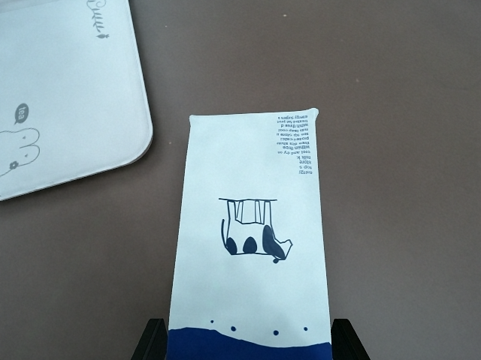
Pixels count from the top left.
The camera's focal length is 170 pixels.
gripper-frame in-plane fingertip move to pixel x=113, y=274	left by 4.4in, then down by 0.9in
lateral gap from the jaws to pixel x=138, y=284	left by 3.6in
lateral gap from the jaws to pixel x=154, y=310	left by 2.9in
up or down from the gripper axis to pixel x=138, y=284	down
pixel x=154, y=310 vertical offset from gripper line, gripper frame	down by 1.7in
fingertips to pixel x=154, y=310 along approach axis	1.0in
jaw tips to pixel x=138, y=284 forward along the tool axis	1.4in
